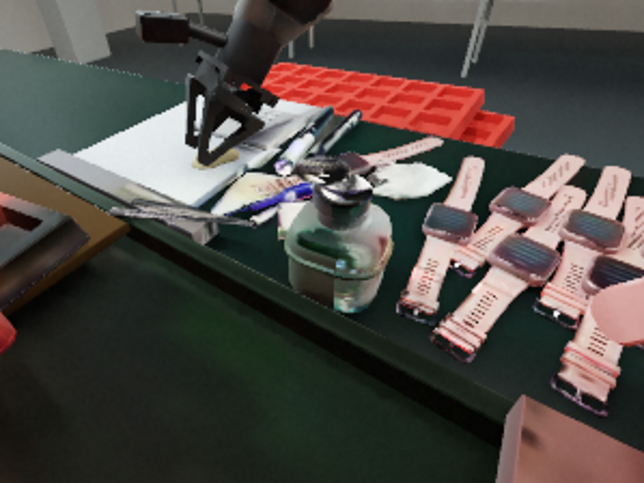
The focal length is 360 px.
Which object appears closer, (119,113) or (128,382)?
(128,382)

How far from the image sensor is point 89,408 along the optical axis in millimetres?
203

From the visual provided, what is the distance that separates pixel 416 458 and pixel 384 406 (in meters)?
0.027

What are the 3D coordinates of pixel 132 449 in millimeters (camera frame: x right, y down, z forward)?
(-106, 112, 192)

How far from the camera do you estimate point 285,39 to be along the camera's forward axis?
33.7cm

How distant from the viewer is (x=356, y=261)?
0.230 meters

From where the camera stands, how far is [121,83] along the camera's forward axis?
64.2 centimetres

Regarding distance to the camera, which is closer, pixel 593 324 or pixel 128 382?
pixel 128 382

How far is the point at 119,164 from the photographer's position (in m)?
0.387

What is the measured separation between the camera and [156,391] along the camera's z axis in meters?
0.214

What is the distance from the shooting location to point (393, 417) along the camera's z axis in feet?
0.722

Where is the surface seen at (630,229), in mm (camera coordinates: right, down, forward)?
(248, -16, 348)

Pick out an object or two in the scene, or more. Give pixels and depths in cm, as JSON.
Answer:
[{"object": "clear dispenser bottle", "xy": [356, 255], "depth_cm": 23.0}, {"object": "pink watch", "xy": [455, 225], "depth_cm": 32.7}]

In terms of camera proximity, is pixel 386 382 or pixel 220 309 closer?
pixel 386 382

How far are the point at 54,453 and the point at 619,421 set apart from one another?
30.3 cm

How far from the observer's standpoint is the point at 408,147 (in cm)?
44.8

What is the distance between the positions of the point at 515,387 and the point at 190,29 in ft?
1.198

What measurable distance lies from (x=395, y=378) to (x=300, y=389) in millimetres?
55
